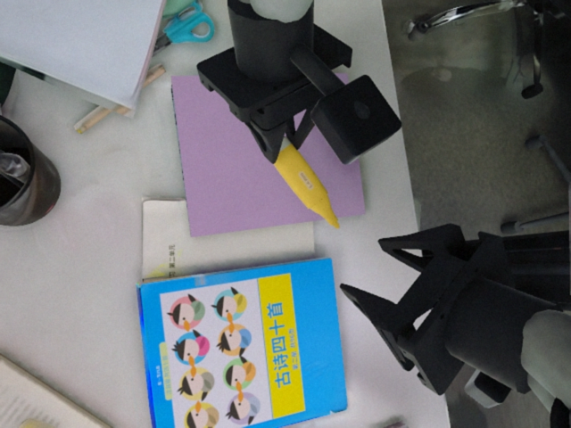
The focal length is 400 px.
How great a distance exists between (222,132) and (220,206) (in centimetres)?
8.1

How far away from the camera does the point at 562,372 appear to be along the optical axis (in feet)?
0.638

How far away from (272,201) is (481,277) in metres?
0.243

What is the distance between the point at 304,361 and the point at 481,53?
1.493 m

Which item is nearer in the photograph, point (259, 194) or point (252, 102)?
point (252, 102)

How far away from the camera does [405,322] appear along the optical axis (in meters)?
0.260

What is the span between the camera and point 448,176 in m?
1.395

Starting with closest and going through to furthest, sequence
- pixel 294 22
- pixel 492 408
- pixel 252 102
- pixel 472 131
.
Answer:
pixel 294 22 → pixel 252 102 → pixel 492 408 → pixel 472 131

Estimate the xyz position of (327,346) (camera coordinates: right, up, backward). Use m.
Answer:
(0.048, -0.149, -0.453)

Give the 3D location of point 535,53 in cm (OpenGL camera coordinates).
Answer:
(92.5, 59.2, -149.0)

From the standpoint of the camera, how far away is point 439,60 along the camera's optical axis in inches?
57.17

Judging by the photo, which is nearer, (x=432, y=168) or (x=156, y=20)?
(x=156, y=20)

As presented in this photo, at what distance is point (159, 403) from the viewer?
399 millimetres

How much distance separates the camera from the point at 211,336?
0.416 meters

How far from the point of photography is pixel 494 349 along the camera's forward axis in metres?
0.232

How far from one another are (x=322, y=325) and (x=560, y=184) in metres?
1.500

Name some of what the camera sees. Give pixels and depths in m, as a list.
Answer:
- light brown pen (92, 121): 0.418 m
- black swivel chair (513, 227): 1.374 m
- blue handled scissors (174, 31): 0.458 m
- blue picture cover book (214, 322): 0.417 m
- yellow highlighter (306, 187): 0.379 m

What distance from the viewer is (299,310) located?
444 millimetres
